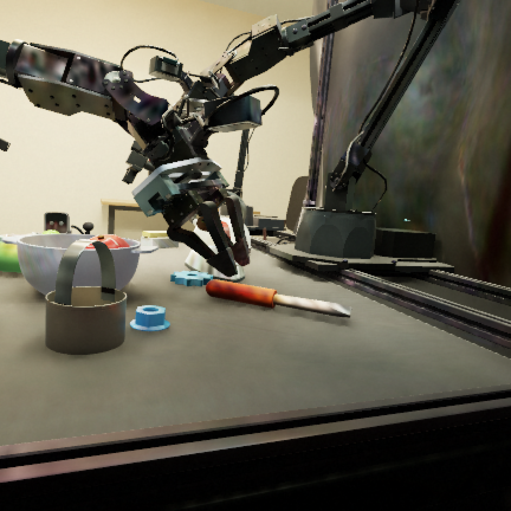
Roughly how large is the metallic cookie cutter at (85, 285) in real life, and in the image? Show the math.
Actual size ≈ 7.9 cm
Opposite edges: (85, 238), (85, 354)
Size in pixels = 354 - 238 = 116 px
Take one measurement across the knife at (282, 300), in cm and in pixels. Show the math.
Actual size ≈ 15.3 cm
Opposite edges: (205, 286), (351, 313)
Size in pixels = √((351 - 205)² + (313 - 286)²) = 148 px
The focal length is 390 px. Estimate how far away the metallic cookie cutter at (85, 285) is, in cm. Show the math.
Depth = focal length · actual size / size in pixels = 390 · 7.9 / 116 = 26.6 cm
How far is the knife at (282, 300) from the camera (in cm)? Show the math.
Depth = focal length · actual size / size in pixels = 390 · 15.3 / 148 = 40.3 cm
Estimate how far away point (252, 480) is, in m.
0.153
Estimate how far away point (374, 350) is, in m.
0.312
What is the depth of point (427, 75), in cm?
73.2
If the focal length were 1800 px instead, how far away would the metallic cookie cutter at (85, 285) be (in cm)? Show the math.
Depth = focal length · actual size / size in pixels = 1800 · 7.9 / 116 = 122.6 cm
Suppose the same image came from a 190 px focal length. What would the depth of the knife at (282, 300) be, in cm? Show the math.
Depth = focal length · actual size / size in pixels = 190 · 15.3 / 148 = 19.6 cm
